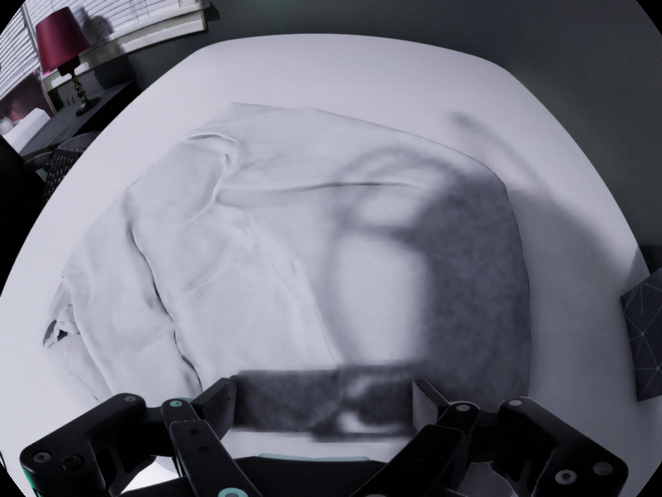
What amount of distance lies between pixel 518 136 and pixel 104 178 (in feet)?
1.715

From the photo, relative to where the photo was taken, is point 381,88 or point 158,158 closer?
point 158,158

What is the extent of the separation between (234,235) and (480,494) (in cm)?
20.9

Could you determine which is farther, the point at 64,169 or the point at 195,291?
the point at 64,169

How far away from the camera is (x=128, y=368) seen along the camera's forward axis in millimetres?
110

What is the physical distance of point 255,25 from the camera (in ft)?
1.777

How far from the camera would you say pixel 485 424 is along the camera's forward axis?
0.223 feet

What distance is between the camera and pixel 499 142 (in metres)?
0.269

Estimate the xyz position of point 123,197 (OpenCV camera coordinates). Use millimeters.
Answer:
(-176, -43, 180)

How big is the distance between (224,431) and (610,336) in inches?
11.56

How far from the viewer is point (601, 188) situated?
243 mm

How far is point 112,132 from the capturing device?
29.2cm

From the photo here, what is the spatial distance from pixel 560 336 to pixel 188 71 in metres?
0.666

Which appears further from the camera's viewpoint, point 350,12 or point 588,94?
point 350,12

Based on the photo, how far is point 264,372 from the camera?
12.3cm

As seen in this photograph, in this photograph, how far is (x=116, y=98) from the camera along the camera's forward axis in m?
0.589

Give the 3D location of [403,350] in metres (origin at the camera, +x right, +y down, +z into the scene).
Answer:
(0.036, 0.051, 0.125)

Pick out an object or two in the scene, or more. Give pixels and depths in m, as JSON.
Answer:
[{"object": "lamp", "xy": [86, 105], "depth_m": 0.535}]
